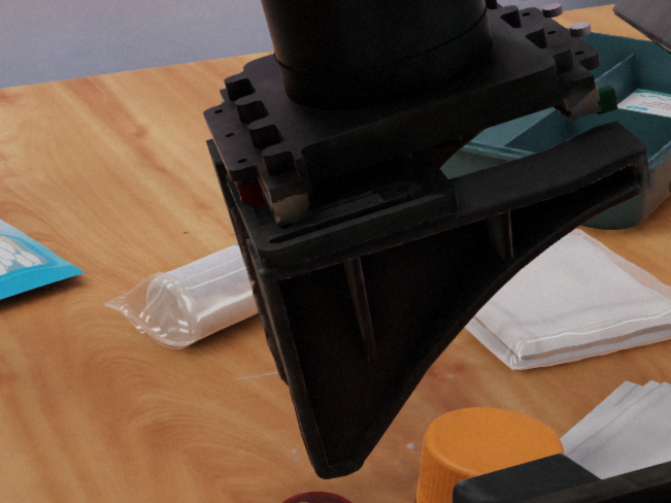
[request] What's the depth to the white wrapped cylinder at <197, 295>?
1) 10.1 cm 2) 30.6 cm 3) 17.6 cm 4) 53.2 cm
[reply] 4) 53.2 cm
[request] Estimate how far the surface at <75, 91> lies from the white wrapped cylinder at <197, 295> in the physical scene.
1) 16.8 cm 2) 33.7 cm
[reply] 2) 33.7 cm
[request] hey which is further back, the surface at <602, 379> or the surface at <406, 393>
1) the surface at <406, 393> 2) the surface at <602, 379>
[reply] 2) the surface at <602, 379>
[request] The surface at <75, 91> closer than the surface at <235, 18>?
1) Yes 2) No
[reply] 1) Yes
[request] Depth estimate for the surface at <321, 249>, please.
1) 33.3 cm 2) 65.5 cm
[reply] 1) 33.3 cm
[request] i need the depth for the surface at <281, 257>
1) 105.2 cm 2) 33.1 cm 3) 18.6 cm 4) 59.1 cm
[reply] 2) 33.1 cm
[request] Not the pixel distance, the real one: how far is the surface at <602, 379> from the surface at <321, 249>?
1) 22.0 cm 2) 13.9 cm 3) 35.0 cm
[reply] 1) 22.0 cm
